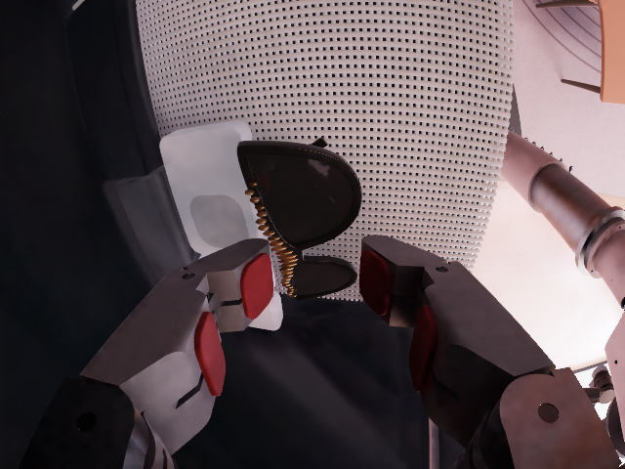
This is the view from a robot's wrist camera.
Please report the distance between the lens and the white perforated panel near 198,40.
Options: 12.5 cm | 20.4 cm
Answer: 12.5 cm
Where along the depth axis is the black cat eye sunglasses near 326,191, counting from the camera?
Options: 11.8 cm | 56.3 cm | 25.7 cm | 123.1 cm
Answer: 11.8 cm
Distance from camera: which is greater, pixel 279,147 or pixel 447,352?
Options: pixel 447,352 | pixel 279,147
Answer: pixel 279,147
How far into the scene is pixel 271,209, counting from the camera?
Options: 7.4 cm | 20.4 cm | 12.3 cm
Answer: 12.3 cm
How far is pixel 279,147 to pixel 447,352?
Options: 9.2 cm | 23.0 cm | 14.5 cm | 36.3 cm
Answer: 9.2 cm
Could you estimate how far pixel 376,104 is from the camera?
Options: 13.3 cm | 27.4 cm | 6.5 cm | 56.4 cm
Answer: 13.3 cm
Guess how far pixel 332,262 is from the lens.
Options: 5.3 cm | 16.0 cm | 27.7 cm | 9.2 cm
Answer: 16.0 cm
